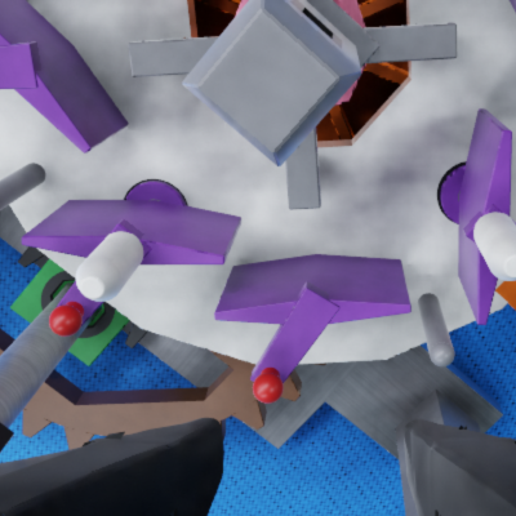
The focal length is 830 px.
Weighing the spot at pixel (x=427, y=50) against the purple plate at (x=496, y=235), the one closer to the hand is the purple plate at (x=496, y=235).
